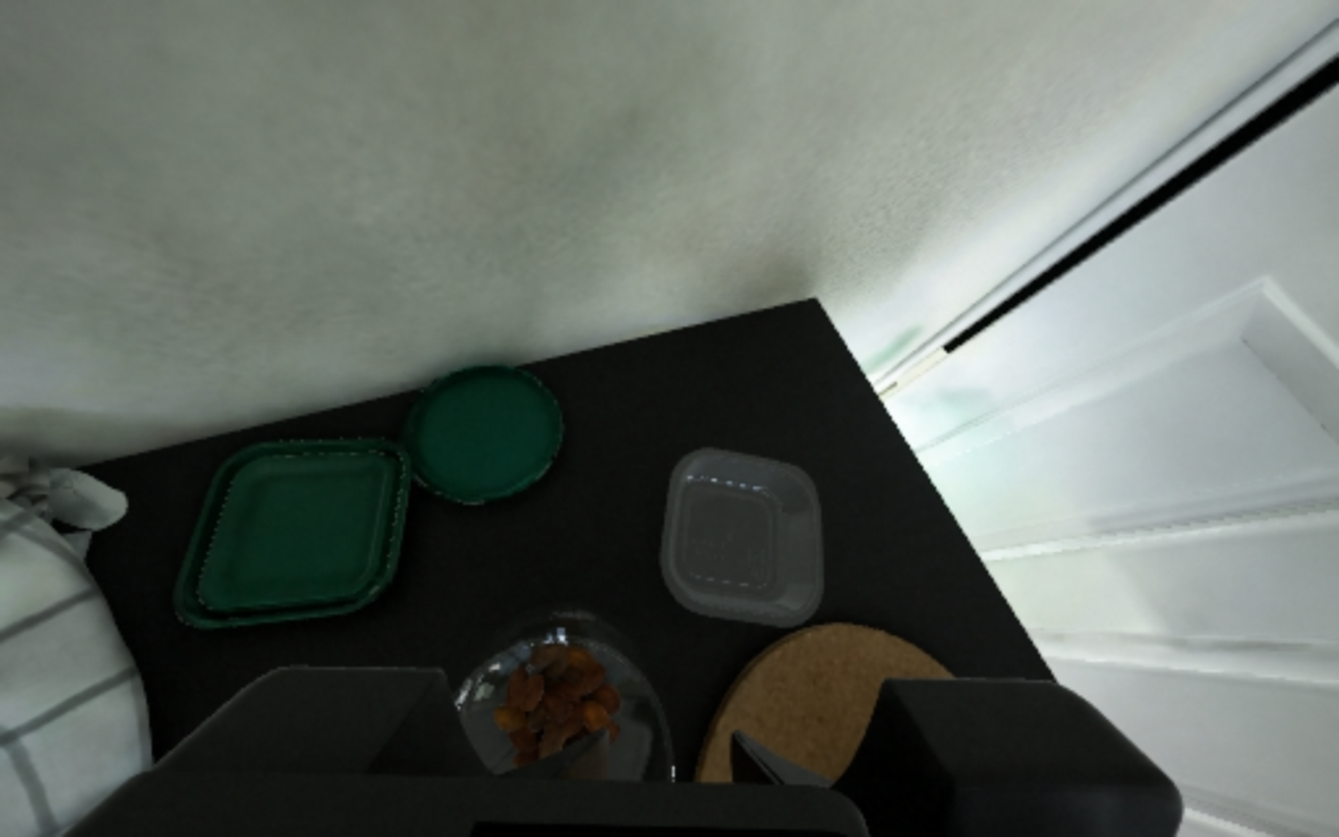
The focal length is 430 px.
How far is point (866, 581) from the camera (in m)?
0.270
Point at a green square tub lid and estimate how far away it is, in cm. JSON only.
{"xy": [333, 561], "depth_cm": 21.7}
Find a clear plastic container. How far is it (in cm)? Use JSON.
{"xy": [730, 519], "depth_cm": 26.7}
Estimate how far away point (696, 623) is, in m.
0.241
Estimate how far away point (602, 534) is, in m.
0.251
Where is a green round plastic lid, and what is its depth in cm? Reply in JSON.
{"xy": [519, 422], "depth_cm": 26.7}
